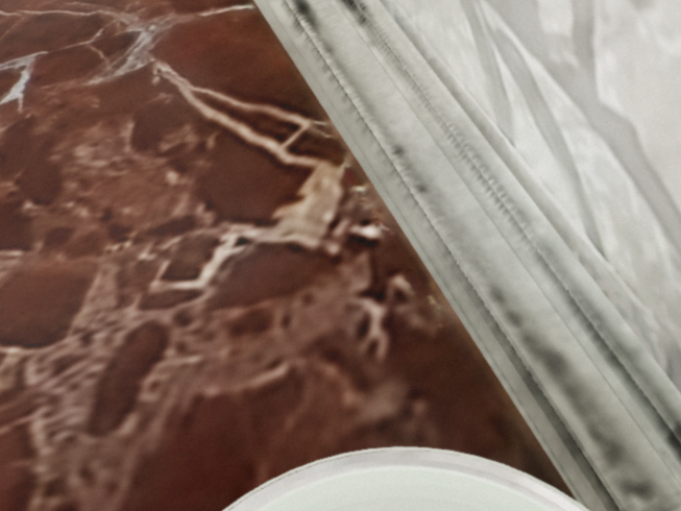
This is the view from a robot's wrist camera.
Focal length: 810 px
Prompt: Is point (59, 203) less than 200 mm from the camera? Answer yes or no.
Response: no

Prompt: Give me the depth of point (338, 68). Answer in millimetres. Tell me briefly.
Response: Estimated at 371 mm.

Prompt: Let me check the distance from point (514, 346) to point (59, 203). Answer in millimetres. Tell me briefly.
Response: Around 167 mm, point to point.

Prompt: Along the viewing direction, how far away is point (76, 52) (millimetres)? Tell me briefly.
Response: 333 mm from the camera.

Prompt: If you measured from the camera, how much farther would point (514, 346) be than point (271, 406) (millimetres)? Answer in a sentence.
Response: That's about 48 mm.

